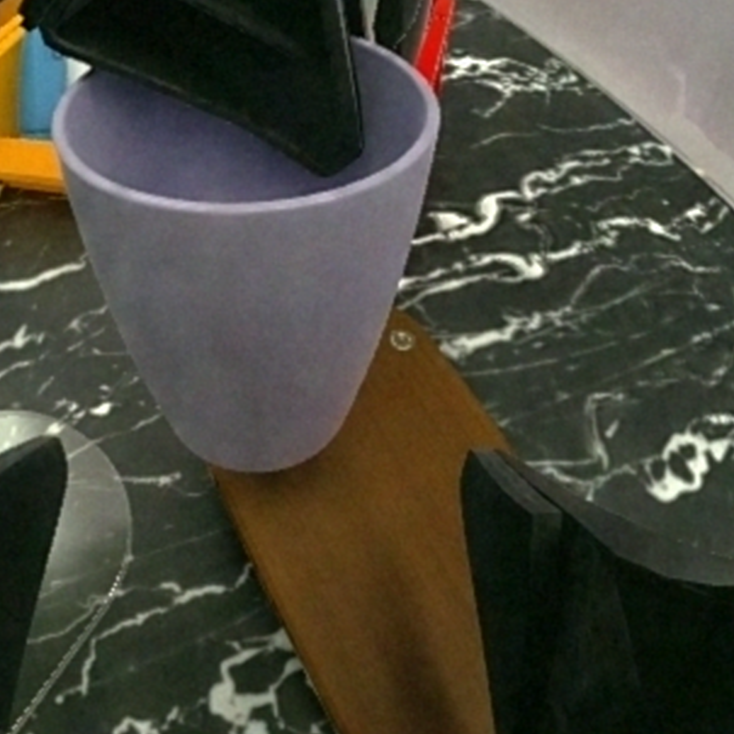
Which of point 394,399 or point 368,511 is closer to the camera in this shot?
point 368,511

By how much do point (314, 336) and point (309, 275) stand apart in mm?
19

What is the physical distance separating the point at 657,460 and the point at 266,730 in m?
0.19

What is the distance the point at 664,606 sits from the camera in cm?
7.2

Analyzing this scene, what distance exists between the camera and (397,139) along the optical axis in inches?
6.00

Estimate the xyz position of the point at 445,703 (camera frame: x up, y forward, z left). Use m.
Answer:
(-0.101, 0.189, -0.025)

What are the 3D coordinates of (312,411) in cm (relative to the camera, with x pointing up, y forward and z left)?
(-1.1, 16.4, 1.3)

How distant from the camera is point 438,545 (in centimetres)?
22.1

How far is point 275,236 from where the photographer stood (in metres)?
0.11

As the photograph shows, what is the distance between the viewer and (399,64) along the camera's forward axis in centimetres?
14.2

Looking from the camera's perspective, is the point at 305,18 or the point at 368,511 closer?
the point at 305,18

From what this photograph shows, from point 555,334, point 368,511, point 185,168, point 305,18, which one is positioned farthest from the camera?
point 555,334

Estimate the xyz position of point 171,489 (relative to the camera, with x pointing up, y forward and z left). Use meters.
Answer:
(-0.048, 0.255, 0.076)

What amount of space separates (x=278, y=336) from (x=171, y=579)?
0.468 ft

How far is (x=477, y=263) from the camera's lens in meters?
0.34

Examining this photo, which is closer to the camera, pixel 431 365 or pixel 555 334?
pixel 431 365

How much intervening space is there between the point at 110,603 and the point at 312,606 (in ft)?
0.26

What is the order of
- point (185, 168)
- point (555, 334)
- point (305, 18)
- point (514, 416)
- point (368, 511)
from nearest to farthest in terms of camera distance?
point (305, 18)
point (185, 168)
point (368, 511)
point (514, 416)
point (555, 334)

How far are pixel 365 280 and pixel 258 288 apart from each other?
0.075ft

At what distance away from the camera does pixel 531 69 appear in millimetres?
477

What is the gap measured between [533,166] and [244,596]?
301 mm

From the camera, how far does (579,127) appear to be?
0.43 metres

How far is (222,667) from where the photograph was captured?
8.52 inches
